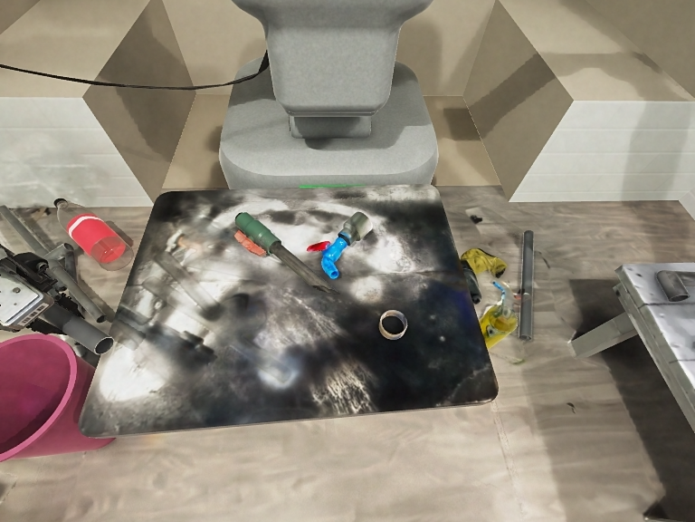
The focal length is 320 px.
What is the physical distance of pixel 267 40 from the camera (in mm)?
496

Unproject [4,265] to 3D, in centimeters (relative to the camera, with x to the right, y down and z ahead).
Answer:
(-36.1, 0.4, 34.2)

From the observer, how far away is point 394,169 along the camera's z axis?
770 millimetres

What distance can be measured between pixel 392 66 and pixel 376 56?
0.142ft

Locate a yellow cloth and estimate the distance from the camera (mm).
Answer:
(477, 258), 918 mm

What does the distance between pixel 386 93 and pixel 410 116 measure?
1.037 feet

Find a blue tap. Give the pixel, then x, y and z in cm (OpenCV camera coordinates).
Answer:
(356,225), at (1.6, -6.6, 59.5)

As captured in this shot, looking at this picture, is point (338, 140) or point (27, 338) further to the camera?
point (338, 140)

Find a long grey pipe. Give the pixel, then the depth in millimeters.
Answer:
(528, 268), 905 millimeters

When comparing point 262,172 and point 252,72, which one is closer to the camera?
point 262,172

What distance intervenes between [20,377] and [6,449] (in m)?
0.115

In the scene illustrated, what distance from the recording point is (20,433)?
1.892 feet

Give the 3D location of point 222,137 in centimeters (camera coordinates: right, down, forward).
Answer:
(-31.5, -31.0, 81.4)

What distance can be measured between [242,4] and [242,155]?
1.191ft

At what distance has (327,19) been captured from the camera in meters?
0.455

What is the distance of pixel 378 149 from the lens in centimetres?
78.2

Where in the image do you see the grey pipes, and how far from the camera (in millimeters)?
[54,265], 842 millimeters

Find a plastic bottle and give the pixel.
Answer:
(85,226)

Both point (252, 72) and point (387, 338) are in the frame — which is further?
point (252, 72)

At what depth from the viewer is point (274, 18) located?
0.451 m

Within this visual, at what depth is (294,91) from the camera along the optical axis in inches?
21.43

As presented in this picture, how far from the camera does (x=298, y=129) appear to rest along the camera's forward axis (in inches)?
30.20
